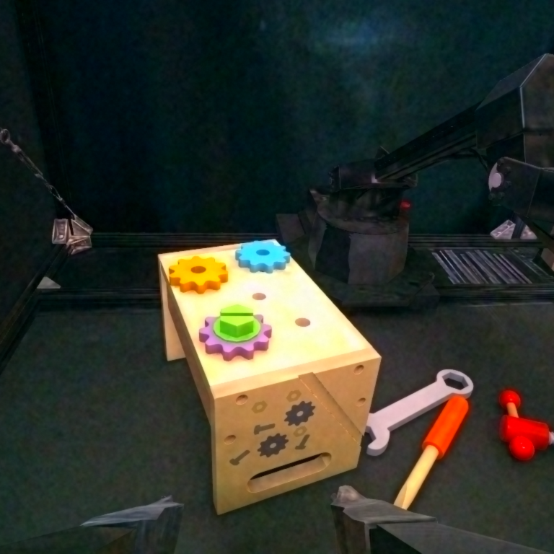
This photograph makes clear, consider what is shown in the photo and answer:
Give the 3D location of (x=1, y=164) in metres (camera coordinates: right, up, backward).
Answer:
(-0.320, 0.130, -0.532)

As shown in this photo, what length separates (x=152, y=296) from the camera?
0.592 m

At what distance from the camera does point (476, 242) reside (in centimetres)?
80.6

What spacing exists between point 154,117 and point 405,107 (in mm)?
385

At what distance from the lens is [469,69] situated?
677mm

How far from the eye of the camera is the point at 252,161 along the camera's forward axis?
2.437 feet

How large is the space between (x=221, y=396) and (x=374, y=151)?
59.4 cm

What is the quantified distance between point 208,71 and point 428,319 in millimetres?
456

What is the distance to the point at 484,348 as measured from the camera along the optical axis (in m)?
0.557

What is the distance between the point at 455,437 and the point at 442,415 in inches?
0.96

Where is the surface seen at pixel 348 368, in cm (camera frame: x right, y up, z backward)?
(5.1, -6.5, -32.6)

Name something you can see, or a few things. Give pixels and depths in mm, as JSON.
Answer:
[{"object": "wooden toy", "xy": [251, 420], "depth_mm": 315}, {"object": "purple gear", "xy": [228, 349], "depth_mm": 319}, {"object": "blue gear", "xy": [265, 253], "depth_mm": 456}, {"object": "green screw", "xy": [241, 329], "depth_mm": 326}, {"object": "orange screwdriver", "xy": [451, 414], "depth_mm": 435}, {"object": "toy wrench", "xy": [402, 407], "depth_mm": 452}]

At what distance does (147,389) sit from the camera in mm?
470

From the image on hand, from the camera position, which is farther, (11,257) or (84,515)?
(11,257)

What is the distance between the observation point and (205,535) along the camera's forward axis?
1.126 feet

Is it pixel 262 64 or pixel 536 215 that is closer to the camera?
pixel 536 215

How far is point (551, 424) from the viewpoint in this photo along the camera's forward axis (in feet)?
1.497

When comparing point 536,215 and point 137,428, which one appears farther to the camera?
point 137,428
